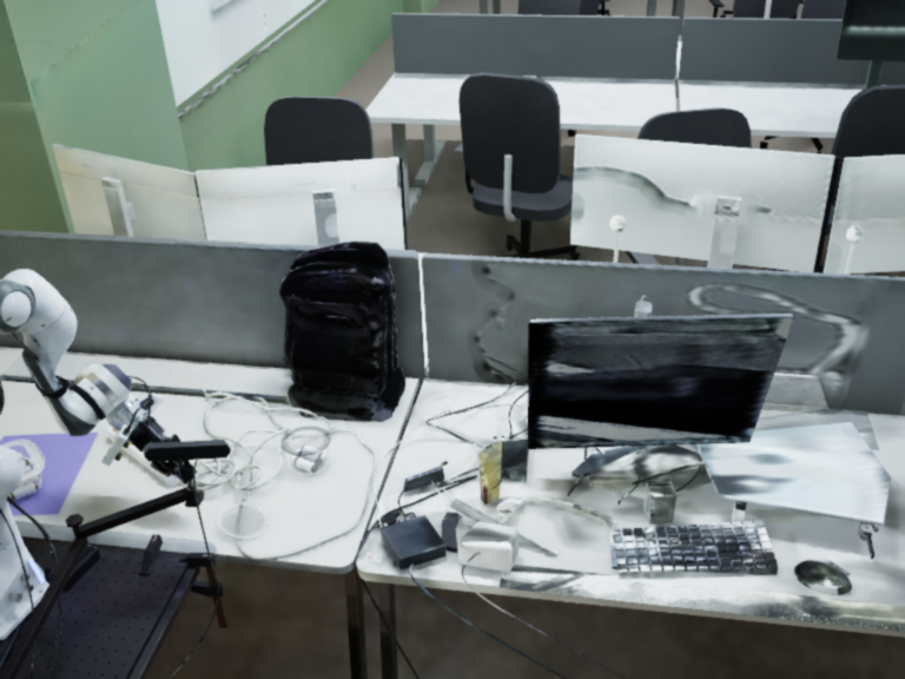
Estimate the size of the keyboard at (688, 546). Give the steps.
Physical size ≈ 36.1 cm
Edges: (610, 546), (771, 546)
Apparent size = 771 − 610 = 161 px
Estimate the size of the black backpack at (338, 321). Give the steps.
Physical size ≈ 48.9 cm
Edges: (330, 245), (349, 420)
Apparent size = √((349 − 330)² + (420 − 245)²) = 176 px
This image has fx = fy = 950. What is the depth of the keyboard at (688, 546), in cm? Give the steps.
Depth = focal length × physical size ÷ apparent size = 950 × 36.1 ÷ 161 = 213.0 cm
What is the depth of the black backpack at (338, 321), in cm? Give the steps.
Depth = focal length × physical size ÷ apparent size = 950 × 48.9 ÷ 176 = 263.9 cm
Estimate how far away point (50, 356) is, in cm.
200.7
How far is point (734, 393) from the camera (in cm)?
224.2
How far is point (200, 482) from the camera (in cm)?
235.9
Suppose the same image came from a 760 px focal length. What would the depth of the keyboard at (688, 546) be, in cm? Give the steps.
Depth = focal length × physical size ÷ apparent size = 760 × 36.1 ÷ 161 = 170.4 cm
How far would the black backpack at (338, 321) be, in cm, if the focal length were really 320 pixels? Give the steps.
Depth = focal length × physical size ÷ apparent size = 320 × 48.9 ÷ 176 = 88.9 cm
